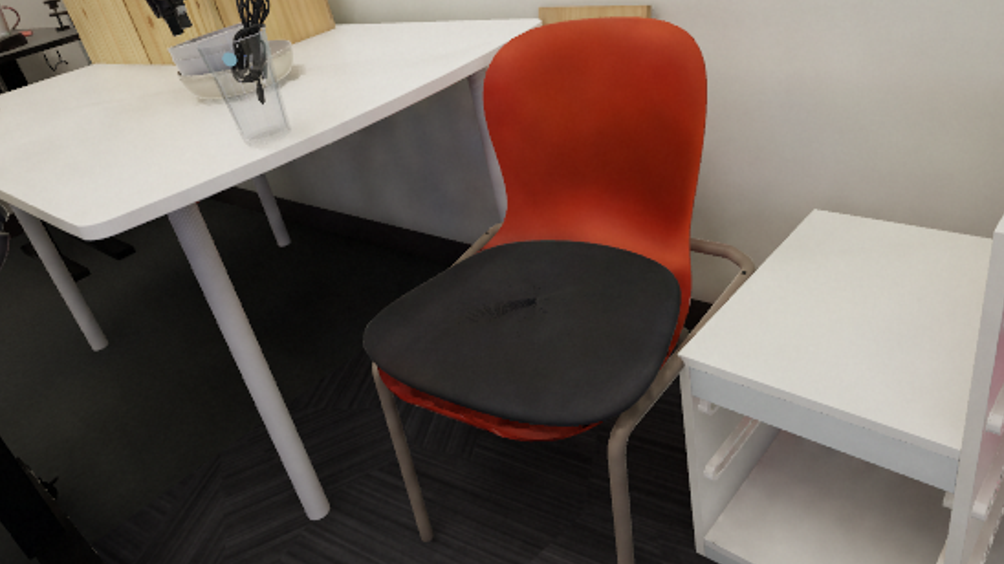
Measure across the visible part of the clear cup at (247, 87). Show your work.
True size ≈ 7.8 cm
Edges: (221, 95), (278, 80)
Size in the image = sqrt((278 - 221)^2 + (95 - 80)^2) = 59 px
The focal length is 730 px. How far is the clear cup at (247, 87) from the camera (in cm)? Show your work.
Depth = focal length * true size / size in the image = 730 * 7.8 / 59 = 96.5 cm
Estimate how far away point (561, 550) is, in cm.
119.9
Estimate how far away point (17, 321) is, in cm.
241.2
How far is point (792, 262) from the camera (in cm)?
109.1
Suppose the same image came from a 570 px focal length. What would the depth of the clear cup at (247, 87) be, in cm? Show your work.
Depth = focal length * true size / size in the image = 570 * 7.8 / 59 = 75.4 cm
